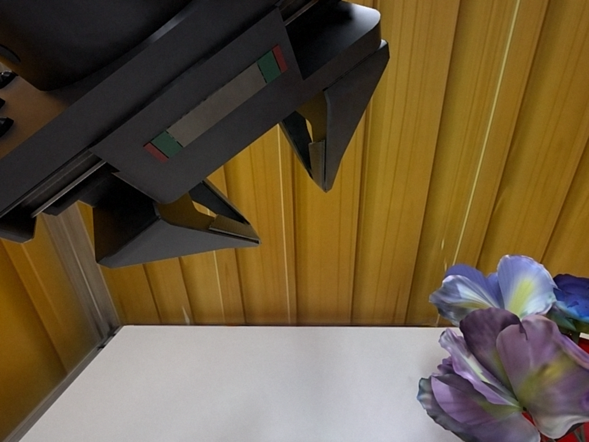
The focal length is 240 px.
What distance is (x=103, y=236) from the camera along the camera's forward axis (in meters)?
0.07

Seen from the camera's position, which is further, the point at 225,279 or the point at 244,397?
the point at 225,279

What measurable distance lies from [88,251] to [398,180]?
2.002ft

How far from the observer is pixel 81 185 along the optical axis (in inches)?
2.57

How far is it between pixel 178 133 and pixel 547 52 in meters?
0.53

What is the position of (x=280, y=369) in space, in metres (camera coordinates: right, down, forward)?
(-0.025, 0.259, 0.423)

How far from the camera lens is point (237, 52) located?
45mm

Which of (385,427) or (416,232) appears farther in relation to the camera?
(416,232)

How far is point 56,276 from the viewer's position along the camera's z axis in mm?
454

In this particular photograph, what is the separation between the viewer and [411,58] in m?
0.35

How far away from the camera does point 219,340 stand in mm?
485

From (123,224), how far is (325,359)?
1.514 ft

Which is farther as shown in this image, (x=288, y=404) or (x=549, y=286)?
(x=288, y=404)

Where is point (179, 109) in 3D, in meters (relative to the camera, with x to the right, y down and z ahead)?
(-0.022, -0.021, 0.047)

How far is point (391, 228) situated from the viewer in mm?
445

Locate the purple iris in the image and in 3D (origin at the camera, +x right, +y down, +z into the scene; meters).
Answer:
[548, 365], at (0.183, 0.104, 0.175)

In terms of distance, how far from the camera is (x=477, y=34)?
0.34 meters

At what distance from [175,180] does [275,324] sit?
0.54 meters
